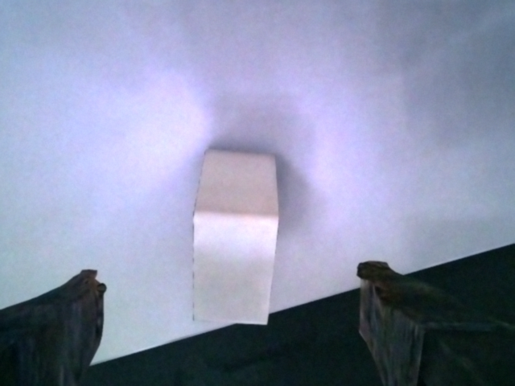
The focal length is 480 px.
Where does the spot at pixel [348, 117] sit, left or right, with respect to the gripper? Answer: right
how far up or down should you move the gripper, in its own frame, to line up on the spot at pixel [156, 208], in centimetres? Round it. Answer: down 2 cm
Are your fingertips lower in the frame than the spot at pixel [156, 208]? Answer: yes
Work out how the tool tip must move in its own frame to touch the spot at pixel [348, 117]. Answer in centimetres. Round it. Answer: right 3 cm; up 1 cm; forward 6 cm
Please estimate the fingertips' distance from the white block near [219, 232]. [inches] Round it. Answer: 1 in
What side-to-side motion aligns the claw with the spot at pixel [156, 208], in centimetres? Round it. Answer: left 3 cm
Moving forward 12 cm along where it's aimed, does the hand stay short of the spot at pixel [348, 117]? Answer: no
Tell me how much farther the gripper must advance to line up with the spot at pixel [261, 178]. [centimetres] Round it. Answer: 4 cm
